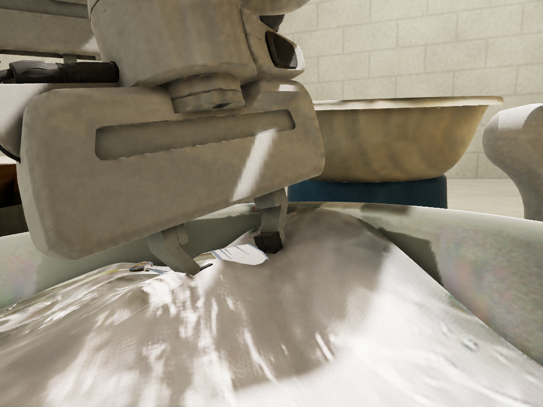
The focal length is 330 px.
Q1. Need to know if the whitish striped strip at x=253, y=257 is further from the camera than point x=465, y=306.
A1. yes

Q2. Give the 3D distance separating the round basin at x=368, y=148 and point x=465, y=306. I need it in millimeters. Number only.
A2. 214

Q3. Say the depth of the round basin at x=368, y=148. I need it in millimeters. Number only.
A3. 356

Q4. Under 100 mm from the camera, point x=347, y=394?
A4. no

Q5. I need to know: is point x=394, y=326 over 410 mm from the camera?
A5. no

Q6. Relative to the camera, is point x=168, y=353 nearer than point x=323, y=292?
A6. yes

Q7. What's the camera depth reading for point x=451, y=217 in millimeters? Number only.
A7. 187

